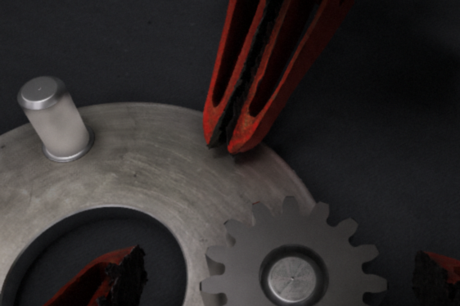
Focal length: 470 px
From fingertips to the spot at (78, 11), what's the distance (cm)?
16.6 centimetres

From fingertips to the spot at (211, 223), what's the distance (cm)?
4.0 centimetres

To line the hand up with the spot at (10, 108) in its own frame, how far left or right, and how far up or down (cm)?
left by 10.0 centimetres / up by 2.5 centimetres

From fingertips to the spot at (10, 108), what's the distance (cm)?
13.2 centimetres

